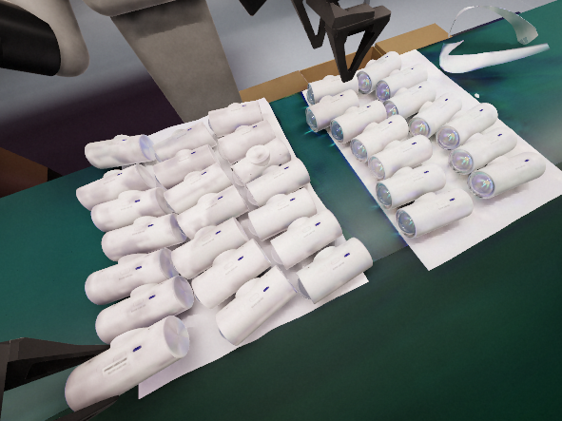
What's the depth of the lamp at (x=521, y=163) in this frame? No need to be exact.
29 centimeters
Does the gap between the lens and the white cylinder at (x=85, y=389) exceed 10 centimeters? (yes/no)
yes
More than 46 centimeters between the camera and the point at (x=483, y=301)? (yes/no)
no
